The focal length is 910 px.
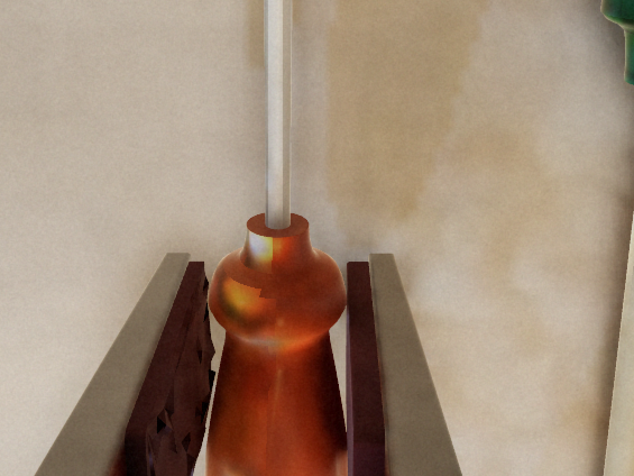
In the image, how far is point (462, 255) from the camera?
0.466ft

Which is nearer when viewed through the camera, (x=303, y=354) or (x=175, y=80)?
(x=303, y=354)

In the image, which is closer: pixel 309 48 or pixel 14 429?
pixel 309 48

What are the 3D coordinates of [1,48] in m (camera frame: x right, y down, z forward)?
(-0.046, -0.028, 0.133)

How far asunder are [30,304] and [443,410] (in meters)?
0.070

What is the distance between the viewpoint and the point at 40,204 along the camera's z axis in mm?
142

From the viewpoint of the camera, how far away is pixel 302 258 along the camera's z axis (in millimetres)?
105

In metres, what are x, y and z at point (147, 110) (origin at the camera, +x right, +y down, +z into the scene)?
(-0.025, -0.019, 0.136)

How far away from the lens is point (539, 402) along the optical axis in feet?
0.490

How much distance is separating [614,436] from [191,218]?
7.5 centimetres

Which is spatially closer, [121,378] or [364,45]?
[121,378]

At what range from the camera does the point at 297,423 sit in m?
0.110

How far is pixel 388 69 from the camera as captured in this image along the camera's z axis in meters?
0.133

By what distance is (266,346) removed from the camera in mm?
106

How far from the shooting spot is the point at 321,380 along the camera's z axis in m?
0.111

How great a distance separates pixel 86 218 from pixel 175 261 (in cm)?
2.7

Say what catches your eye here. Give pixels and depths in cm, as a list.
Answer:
- orange handled screwdriver (295, 445): 11.1 cm
